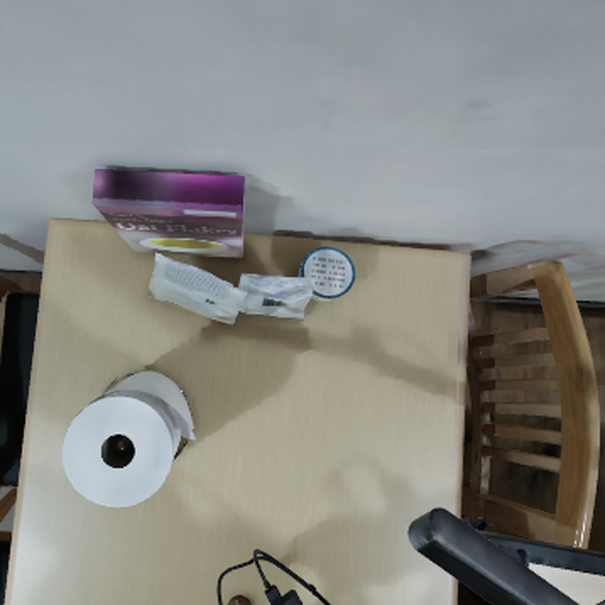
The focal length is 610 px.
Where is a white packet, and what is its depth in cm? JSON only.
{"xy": [286, 294], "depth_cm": 96.7}
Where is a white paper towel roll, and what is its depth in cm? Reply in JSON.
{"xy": [144, 433], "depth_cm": 77.2}
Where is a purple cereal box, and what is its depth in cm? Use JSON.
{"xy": [163, 201], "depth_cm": 77.2}
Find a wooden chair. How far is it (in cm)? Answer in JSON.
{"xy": [21, 320], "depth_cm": 134.9}
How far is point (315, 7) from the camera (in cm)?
42.7
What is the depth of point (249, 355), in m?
1.075
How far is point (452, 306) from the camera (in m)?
1.104
